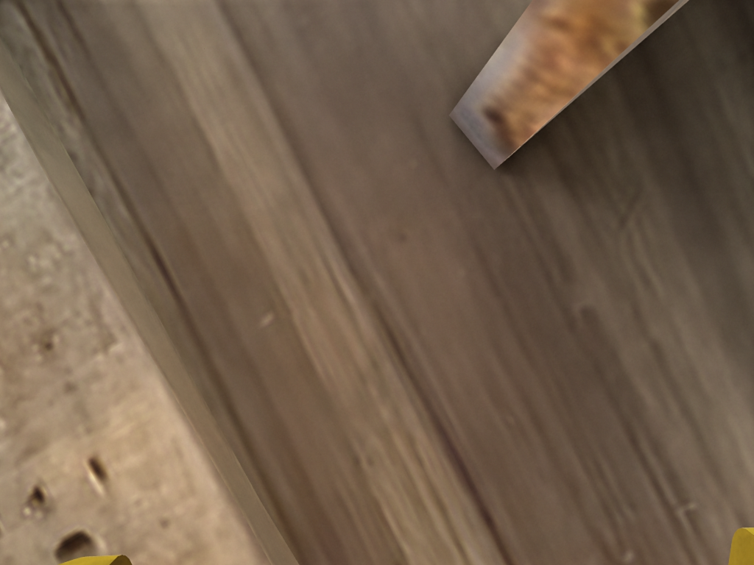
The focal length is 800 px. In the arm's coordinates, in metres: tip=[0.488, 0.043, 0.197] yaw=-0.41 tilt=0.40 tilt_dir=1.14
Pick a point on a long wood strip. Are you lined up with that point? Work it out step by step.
Long wood strip: at (498, 107)
Going straight down, the gripper lands at: (415, 384)
Gap right in the image: about 0.025 m
Gap up in the image: about 0.073 m
Image right, in the arm's axes = (cos(yaw), sin(yaw)) = (cos(-0.41), sin(-0.41)) = (0.917, -0.399)
Image up, in the arm's axes = (-sin(yaw), cos(yaw)) = (0.399, 0.917)
Move = gap right * image right + gap up * image up = 0.025 * (0.917, -0.399) + 0.073 * (0.399, 0.917) = (0.052, 0.057) m
Goal = tip + move = (0.488, 0.043) + (0.052, 0.057) = (0.540, 0.100) m
Distance to move = sqrt(0.052^2 + 0.057^2) = 0.077 m
Lined up (within 0.02 m)? 0.077 >= 0.02, so no
